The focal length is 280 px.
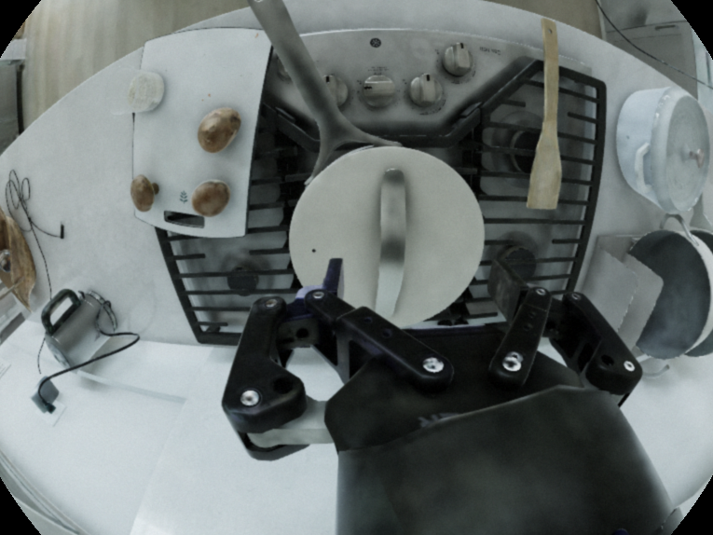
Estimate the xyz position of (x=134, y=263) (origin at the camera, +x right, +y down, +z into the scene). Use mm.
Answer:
(-468, -9, 474)

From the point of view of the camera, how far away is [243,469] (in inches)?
12.87

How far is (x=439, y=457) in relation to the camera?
0.035 metres

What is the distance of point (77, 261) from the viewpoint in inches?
18.65

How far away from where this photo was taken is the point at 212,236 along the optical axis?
38.9cm

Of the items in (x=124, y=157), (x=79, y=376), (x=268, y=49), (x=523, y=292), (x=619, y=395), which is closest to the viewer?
(x=619, y=395)

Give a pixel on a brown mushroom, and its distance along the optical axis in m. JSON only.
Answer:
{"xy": [217, 198], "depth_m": 0.322}

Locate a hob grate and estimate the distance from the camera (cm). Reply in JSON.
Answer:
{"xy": [590, 82], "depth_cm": 26.5}

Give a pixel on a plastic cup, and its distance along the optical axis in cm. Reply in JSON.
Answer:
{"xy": [145, 89], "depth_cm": 24.3}

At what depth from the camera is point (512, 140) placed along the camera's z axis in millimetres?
367

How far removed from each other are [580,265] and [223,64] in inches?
25.77

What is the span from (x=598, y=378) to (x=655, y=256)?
725 millimetres

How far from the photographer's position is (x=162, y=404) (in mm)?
445

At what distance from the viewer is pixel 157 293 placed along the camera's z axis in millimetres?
507

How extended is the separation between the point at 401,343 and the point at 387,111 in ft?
1.153

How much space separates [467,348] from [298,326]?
0.065 m

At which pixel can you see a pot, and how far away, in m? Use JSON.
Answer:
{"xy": [293, 56], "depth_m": 0.190}

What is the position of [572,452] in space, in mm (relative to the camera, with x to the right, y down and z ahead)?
(31, 26, 26)

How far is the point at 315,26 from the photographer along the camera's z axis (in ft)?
0.969

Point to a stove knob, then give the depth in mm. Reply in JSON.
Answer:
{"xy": [384, 93], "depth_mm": 302}

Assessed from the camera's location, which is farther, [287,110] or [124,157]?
[124,157]

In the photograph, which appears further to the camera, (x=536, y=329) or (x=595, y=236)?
(x=595, y=236)
